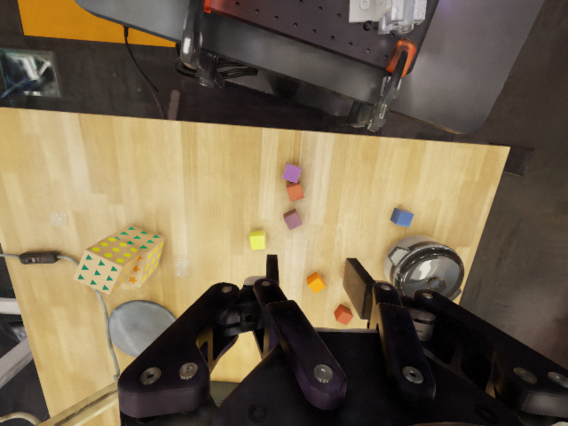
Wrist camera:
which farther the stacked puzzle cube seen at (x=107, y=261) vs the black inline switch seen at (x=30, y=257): The black inline switch.
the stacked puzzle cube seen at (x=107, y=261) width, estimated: 7.9 centimetres.
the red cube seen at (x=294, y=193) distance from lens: 42.3 centimetres.
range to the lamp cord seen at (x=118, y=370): 45.4 centimetres.
